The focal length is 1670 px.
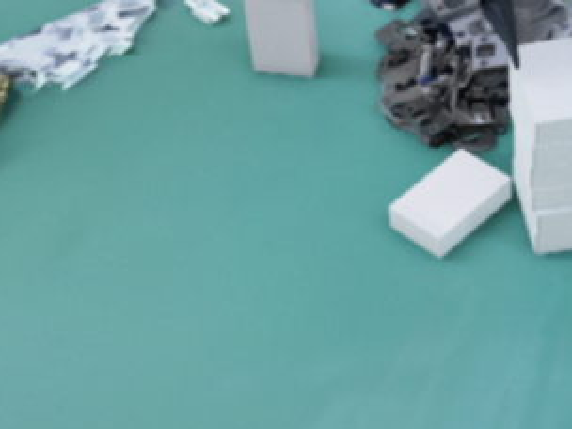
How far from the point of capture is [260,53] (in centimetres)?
191.2

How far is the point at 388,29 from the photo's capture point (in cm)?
194.1

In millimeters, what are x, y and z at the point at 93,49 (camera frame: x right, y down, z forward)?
(-229, -196, 1979)

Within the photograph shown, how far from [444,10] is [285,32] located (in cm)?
20.2

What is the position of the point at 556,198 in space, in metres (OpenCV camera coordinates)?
(0.267, -0.016, 1.651)

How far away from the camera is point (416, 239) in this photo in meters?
1.723

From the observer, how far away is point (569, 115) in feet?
5.179

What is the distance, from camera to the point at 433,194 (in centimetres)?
173.2

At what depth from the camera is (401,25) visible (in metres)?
1.945

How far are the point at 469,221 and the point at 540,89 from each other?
0.177 metres

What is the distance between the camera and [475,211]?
1.716 m

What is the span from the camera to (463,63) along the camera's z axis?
1.878 meters

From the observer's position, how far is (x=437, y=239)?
66.63 inches

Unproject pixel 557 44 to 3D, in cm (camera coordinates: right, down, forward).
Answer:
(26.8, -16.8, 164.9)

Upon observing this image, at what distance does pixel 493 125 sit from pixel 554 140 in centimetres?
24.0
